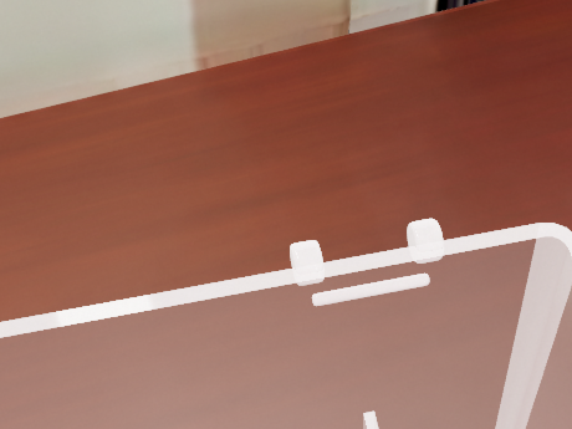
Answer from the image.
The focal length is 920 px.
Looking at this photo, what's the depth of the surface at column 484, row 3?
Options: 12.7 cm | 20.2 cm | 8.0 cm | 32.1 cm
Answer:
32.1 cm
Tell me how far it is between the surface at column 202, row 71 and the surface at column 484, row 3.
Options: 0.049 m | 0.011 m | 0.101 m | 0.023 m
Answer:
0.101 m
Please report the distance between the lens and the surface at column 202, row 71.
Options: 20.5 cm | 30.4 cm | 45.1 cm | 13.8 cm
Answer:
30.4 cm
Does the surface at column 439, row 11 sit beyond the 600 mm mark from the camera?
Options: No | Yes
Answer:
No
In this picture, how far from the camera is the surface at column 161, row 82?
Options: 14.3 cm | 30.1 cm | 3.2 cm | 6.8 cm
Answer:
30.1 cm
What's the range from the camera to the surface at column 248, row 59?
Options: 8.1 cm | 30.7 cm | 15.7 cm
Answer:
30.7 cm
